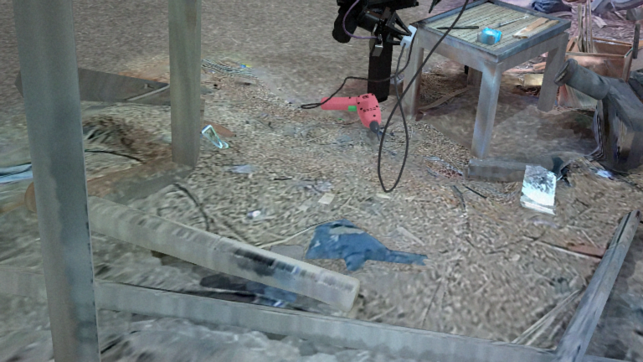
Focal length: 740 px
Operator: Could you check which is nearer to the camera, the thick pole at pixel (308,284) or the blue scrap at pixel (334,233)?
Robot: The thick pole
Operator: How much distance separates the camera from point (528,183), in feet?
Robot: About 6.9 feet
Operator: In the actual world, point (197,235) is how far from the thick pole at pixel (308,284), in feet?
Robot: About 1.0 feet
